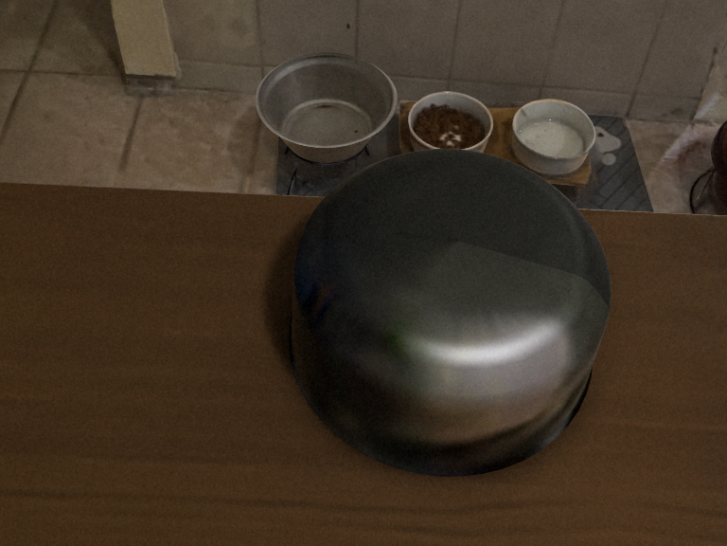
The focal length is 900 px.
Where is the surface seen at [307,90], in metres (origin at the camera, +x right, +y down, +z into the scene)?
(-0.084, -0.273, 1.355)

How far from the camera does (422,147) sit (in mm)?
1337

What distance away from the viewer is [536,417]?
31.0cm

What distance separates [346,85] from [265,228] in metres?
0.994

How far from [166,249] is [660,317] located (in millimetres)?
211

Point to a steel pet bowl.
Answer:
(294, 102)

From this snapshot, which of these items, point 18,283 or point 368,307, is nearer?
point 368,307

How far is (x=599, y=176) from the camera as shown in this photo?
4.788 ft

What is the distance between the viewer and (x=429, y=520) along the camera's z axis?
1.039ft

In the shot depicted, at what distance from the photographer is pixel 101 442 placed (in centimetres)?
33.2

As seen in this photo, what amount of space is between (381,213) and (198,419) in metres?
0.103

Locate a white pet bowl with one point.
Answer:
[568, 139]

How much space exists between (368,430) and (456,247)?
0.072m

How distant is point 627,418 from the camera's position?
0.343m

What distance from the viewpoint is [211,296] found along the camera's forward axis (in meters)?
0.372

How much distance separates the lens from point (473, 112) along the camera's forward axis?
1396 mm

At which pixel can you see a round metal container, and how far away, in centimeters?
(483, 332), 29.2 centimeters

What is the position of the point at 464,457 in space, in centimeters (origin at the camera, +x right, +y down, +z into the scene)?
(3.6, 6.5, 31.7)

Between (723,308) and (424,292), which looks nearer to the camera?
(424,292)

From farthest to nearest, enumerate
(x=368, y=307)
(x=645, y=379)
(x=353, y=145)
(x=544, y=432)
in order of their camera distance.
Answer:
(x=353, y=145), (x=645, y=379), (x=544, y=432), (x=368, y=307)
